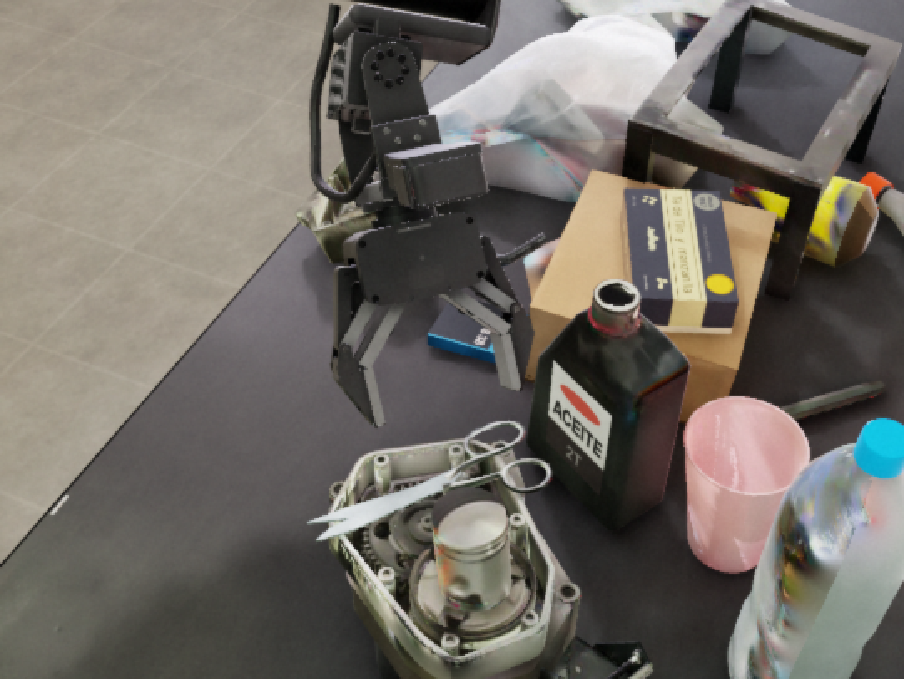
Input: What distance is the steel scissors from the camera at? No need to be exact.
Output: around 79 cm
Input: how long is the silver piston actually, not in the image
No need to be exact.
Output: around 8 cm
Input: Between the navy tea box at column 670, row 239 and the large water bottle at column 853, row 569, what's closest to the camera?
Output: the large water bottle
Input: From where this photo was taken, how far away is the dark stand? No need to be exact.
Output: around 112 cm
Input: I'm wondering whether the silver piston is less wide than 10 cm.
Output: yes
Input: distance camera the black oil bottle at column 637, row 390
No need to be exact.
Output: around 85 cm
